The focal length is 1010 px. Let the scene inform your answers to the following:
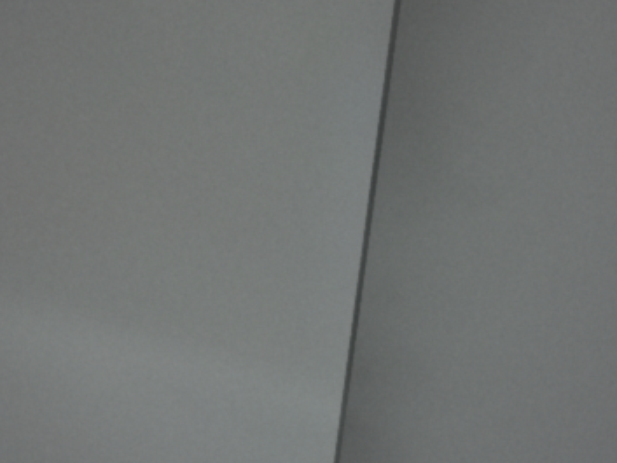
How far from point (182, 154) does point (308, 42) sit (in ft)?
0.681

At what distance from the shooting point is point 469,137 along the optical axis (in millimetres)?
1033

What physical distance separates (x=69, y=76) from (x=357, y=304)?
1.428 ft

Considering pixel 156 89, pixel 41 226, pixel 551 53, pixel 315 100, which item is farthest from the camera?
pixel 41 226

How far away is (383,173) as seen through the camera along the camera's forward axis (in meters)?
1.083

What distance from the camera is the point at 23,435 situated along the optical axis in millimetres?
1387

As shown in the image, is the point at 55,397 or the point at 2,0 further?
the point at 55,397

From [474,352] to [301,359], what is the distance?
203 mm

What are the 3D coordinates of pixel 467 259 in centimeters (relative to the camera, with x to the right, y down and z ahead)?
(16.9, 3.0, 106.8)

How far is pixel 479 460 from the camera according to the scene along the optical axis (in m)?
1.123

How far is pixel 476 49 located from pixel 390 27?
89 millimetres

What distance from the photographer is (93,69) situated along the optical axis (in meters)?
1.182

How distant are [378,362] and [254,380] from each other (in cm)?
15.7

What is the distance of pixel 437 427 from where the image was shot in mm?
1135

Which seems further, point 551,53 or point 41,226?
point 41,226

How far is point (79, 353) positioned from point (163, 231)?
0.744 ft

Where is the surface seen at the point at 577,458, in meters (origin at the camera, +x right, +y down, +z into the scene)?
(0.290, 0.244, 1.073)

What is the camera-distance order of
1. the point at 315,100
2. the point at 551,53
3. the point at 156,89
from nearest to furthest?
the point at 551,53, the point at 315,100, the point at 156,89

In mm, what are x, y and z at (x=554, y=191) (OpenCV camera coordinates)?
(248, -40, 1009)

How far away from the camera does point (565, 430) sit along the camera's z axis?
1.070 metres

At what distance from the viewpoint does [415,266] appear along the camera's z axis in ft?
3.595

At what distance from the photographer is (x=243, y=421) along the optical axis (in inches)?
48.15
